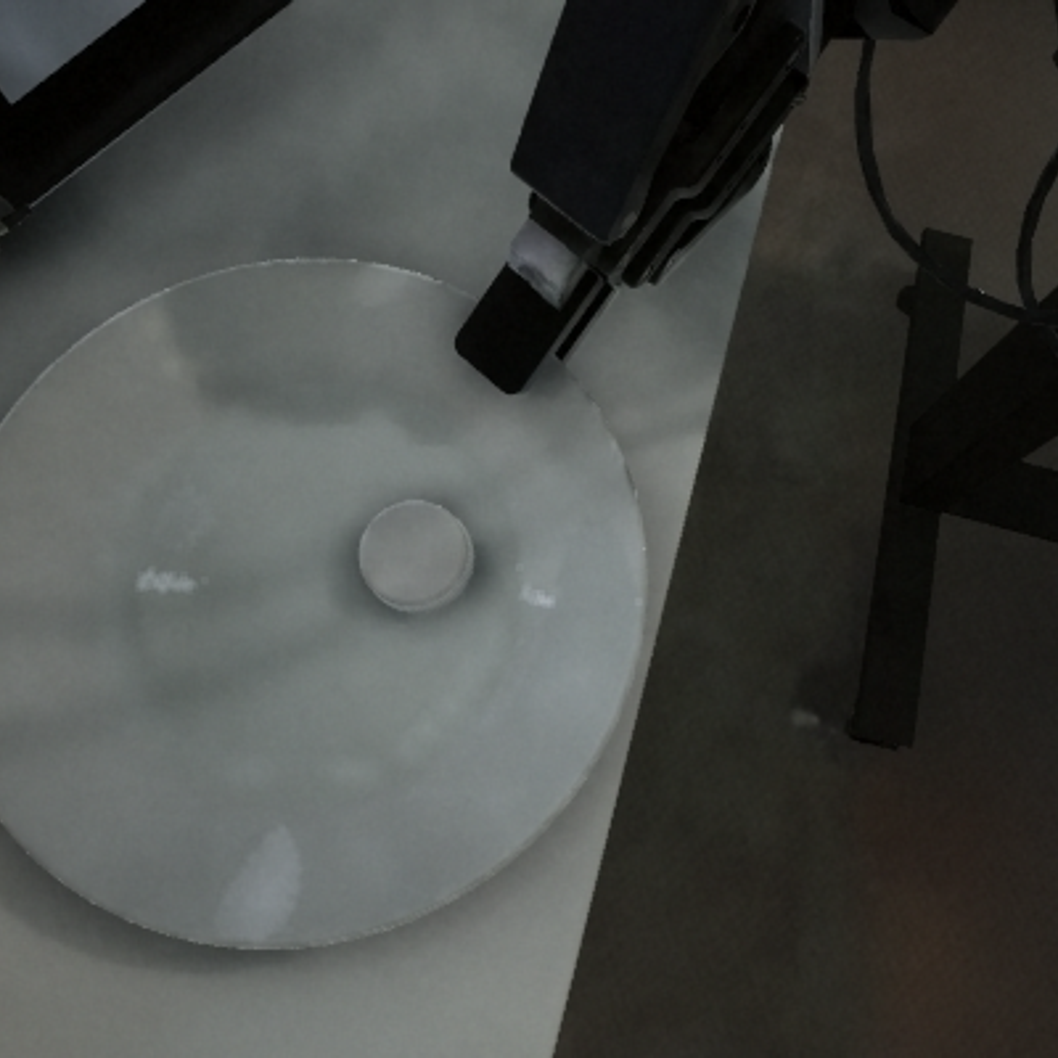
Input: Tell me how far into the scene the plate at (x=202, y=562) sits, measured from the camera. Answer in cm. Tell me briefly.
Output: 23 cm.
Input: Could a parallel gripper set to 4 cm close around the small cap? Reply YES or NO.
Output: YES.
